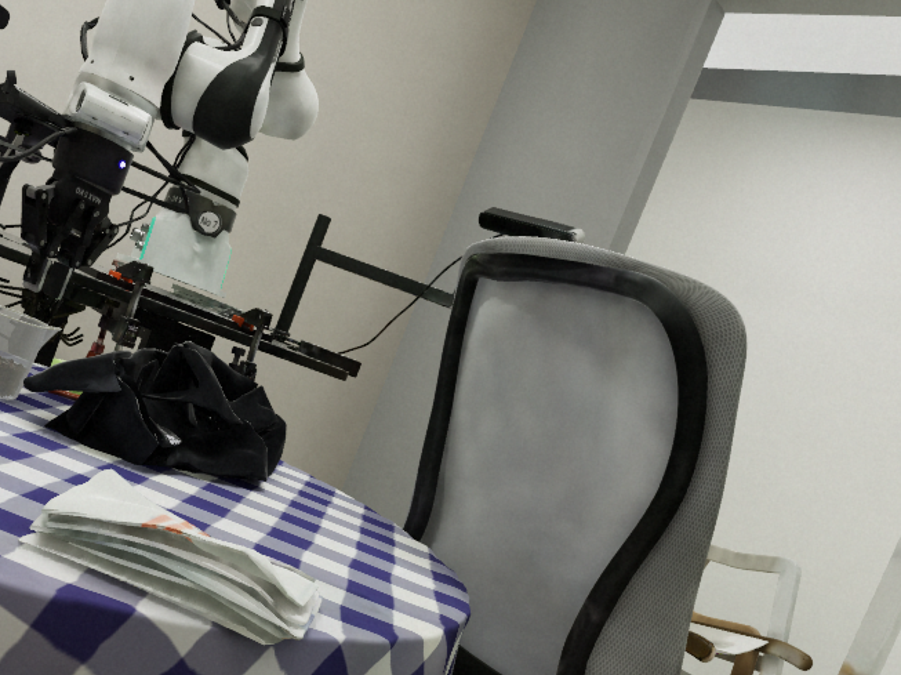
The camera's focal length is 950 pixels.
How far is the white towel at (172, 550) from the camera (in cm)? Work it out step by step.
Real span ≈ 18.4 cm
Opposite edges: (52, 499), (317, 612)
Span in pixels = √((317 - 52)² + (612 - 499)²) = 288 px
Depth = focal length × real span / span in pixels = 950 × 18.4 / 288 = 60.7 cm
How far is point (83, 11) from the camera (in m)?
2.335
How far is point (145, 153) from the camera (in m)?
2.564
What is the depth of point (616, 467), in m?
0.950
